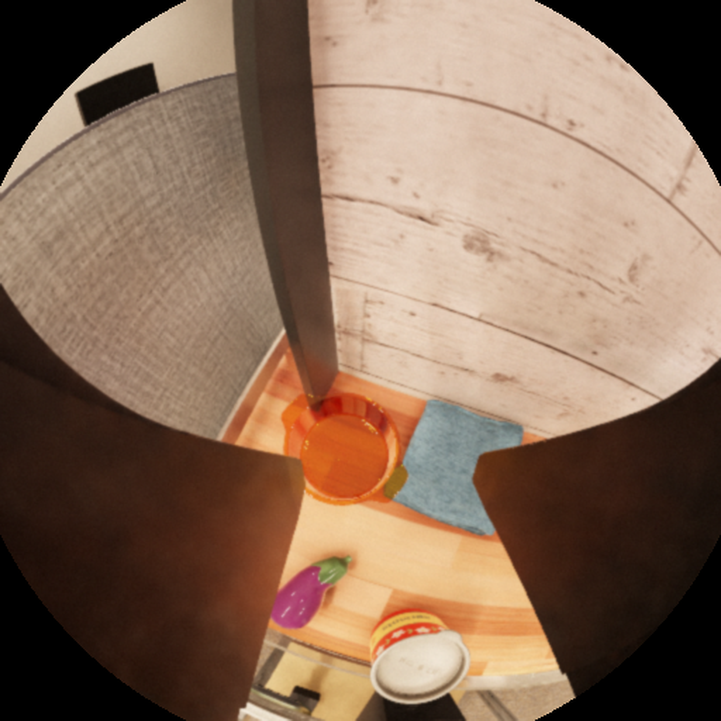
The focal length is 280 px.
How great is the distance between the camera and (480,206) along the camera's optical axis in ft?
0.297

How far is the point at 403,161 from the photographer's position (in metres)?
0.087

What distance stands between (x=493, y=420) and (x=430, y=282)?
6.15 inches

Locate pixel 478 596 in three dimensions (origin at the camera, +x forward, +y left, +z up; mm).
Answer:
(155, -98, -196)

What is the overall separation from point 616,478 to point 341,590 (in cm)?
21.8

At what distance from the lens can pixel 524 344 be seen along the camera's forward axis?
0.142 meters

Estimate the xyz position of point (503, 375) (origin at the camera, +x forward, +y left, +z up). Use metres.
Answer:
(0.174, -0.099, -0.010)

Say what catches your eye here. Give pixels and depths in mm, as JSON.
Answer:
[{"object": "orange clear toy pot", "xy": [347, 433], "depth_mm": 229}, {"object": "purple toy eggplant", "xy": [309, 596], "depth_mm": 138}]

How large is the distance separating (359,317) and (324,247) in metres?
0.057

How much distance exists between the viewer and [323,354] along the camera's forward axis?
202 mm

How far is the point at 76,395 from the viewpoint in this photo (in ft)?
0.041

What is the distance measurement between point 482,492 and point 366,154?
12.9cm

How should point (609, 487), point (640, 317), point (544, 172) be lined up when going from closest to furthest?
1. point (609, 487)
2. point (544, 172)
3. point (640, 317)

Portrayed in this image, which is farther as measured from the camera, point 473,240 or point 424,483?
point 424,483

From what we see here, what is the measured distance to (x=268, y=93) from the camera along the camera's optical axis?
0.055 m

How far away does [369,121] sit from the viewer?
0.076 meters

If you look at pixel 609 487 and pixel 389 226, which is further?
pixel 389 226

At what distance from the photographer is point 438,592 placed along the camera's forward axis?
16.0 cm
